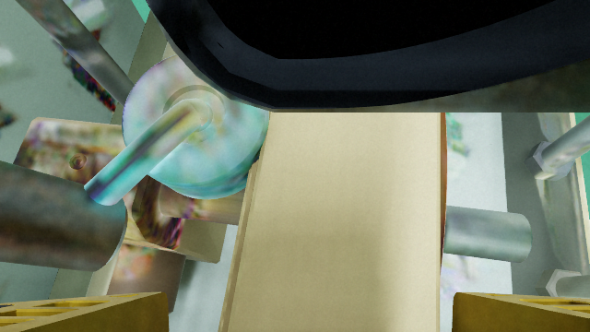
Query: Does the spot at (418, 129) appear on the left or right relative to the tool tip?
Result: right
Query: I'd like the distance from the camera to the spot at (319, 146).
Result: 11.1 centimetres
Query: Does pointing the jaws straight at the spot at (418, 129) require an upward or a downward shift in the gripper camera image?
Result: up
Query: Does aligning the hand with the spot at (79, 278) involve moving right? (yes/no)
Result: no
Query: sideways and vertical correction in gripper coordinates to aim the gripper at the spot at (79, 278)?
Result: left by 22.8 centimetres, down by 11.3 centimetres
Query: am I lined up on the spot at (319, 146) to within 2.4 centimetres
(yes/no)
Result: no
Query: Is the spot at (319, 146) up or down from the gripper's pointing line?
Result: up
